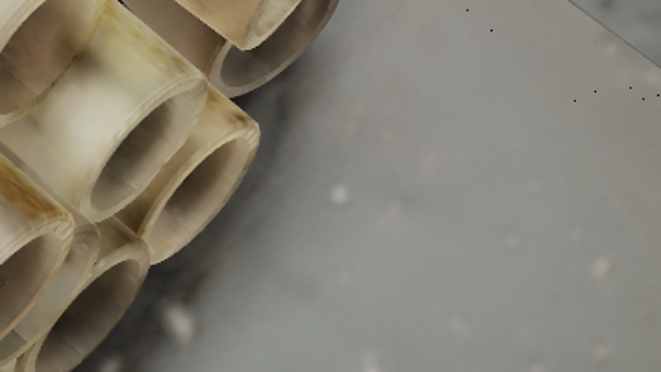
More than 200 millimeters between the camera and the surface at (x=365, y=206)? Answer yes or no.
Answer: Yes
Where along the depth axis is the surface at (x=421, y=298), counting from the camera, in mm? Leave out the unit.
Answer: 441
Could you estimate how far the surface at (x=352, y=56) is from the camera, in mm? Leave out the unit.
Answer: 459
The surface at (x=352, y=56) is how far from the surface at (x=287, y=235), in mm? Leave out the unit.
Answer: 29
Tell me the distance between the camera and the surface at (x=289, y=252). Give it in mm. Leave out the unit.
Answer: 442
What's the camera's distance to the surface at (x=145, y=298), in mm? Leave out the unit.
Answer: 435
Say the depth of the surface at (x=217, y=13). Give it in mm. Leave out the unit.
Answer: 419
